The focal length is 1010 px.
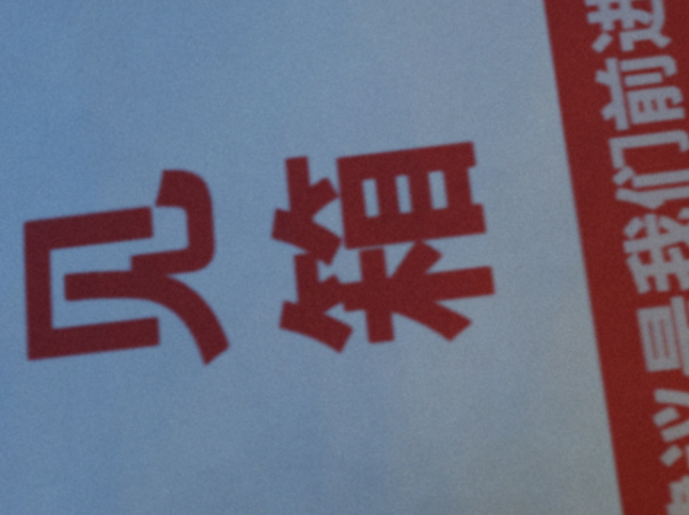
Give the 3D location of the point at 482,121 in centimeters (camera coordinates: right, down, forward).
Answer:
(1.9, -1.8, 13.6)

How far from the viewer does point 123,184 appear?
0.457 ft

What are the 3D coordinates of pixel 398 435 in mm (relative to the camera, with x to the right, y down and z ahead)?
(7, 23, 127)

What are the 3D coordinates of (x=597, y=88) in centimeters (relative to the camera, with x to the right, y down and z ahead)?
(3.4, -2.3, 13.6)

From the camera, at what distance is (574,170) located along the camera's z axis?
134 millimetres

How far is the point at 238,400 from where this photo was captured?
13.1 centimetres

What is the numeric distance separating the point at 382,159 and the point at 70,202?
1.69 inches

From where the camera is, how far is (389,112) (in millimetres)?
138

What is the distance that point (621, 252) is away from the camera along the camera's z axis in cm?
13.0

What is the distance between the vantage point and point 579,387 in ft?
0.41

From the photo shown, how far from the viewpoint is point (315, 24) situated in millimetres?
142

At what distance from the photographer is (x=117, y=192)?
0.14 meters

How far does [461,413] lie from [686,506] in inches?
1.16

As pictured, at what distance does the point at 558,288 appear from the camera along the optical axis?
0.13 m

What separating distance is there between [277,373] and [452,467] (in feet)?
0.08

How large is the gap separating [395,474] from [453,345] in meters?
0.02

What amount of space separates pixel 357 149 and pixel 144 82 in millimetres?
32
